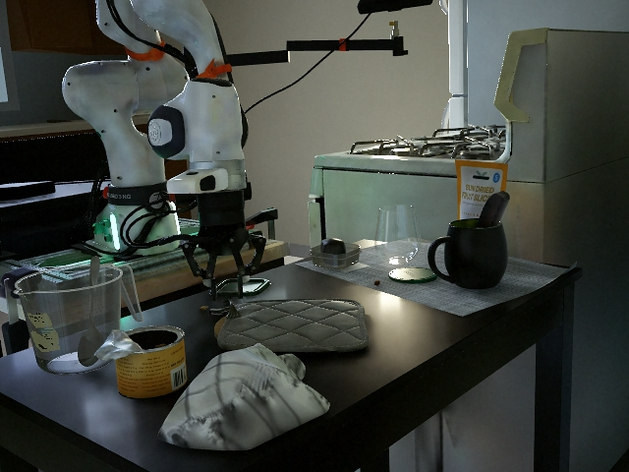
Prompt: i need the depth for the green lid at [426, 274]
I need it in mm.
Response: 1263 mm

Prompt: depth check: the grey pot holder at [306, 324] vs the white checked cloth at [268, 393], which is farther
Response: The grey pot holder

Prompt: Please give distance of the green lid at [426, 274] from the white checked cloth at [268, 393]. I need it in mm.
Response: 584 mm

Prompt: Which is at a greater distance from the camera, the black mug at [474, 259] or point [346, 412]?
Response: The black mug at [474, 259]

Prompt: How far would I have to move to get from the grey pot holder at [306, 324] to point [143, 328] in a straight line in mm?
Response: 235 mm

Prompt: In this picture, how far from the camera is the opened can at [134, 365] in mm?
Response: 827 mm

Prompt: Measure the straight-line distance from point [200, 133] to the clear jug at [52, 304]. I need it in mm.
Response: 357 mm

